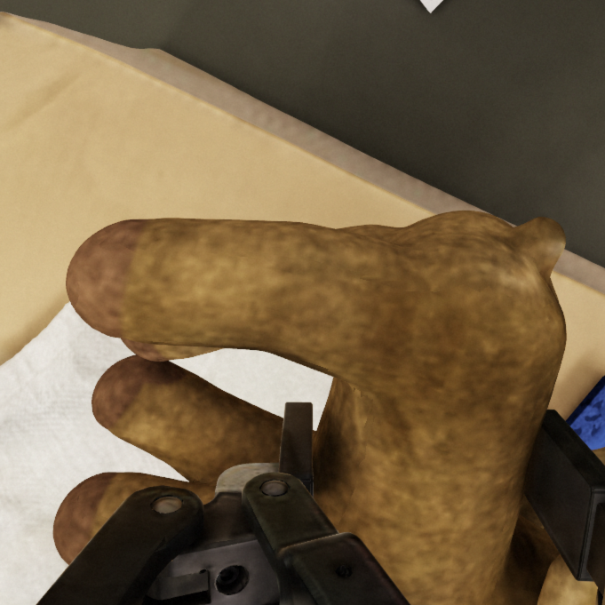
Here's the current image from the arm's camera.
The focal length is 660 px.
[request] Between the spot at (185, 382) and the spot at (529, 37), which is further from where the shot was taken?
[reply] spot at (529, 37)
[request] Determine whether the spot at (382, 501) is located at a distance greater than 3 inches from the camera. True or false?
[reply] True
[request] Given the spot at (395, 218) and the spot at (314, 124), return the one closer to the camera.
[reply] spot at (395, 218)
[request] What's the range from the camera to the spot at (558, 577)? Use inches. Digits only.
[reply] 6.0
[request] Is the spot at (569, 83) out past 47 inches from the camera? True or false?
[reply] False
